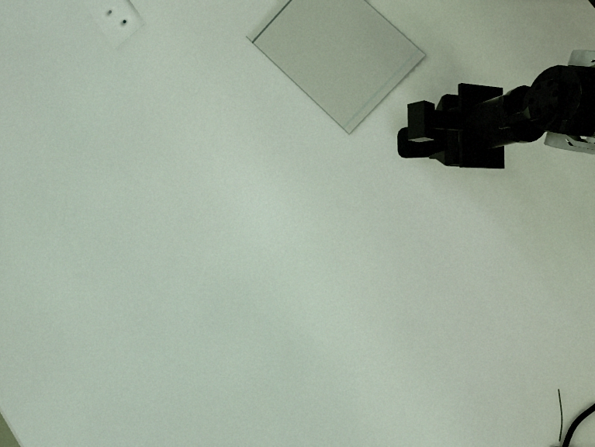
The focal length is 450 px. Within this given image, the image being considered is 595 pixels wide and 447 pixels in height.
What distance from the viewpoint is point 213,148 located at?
761 millimetres

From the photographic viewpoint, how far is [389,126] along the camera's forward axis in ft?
2.349

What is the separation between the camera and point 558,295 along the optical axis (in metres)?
0.674

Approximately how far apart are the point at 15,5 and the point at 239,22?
1.406ft

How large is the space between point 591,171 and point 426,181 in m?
0.238

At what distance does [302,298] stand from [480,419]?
32.8 centimetres

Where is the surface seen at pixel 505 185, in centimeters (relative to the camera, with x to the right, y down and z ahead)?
(31.8, -5.9, 68.8)

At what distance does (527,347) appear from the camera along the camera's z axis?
0.680 metres

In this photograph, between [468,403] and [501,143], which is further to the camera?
[468,403]

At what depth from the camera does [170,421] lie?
766 mm

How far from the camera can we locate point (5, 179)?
82.1 centimetres

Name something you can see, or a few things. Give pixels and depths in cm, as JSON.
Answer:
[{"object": "white rectangular panel", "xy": [125, 22], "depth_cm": 78.6}, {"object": "thin rectangular sheet", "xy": [339, 52], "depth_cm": 72.8}]

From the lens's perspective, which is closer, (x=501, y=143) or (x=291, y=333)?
(x=501, y=143)

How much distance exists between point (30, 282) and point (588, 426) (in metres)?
0.942

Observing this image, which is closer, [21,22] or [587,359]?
[587,359]

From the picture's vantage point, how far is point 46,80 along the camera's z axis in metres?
0.811

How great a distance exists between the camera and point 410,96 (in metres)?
0.711

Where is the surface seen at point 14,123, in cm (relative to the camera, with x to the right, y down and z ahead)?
(-51.6, -18.3, 82.0)
